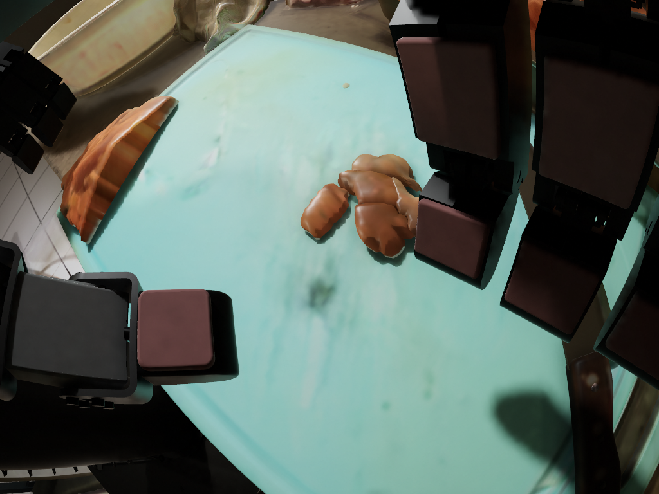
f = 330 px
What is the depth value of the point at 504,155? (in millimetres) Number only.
70
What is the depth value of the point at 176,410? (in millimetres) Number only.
557
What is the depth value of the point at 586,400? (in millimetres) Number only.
115
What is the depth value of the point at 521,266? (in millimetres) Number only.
79
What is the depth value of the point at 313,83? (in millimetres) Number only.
252
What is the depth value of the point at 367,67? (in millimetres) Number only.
250
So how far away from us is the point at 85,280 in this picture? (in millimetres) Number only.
78
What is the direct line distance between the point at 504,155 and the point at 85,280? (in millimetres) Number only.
118
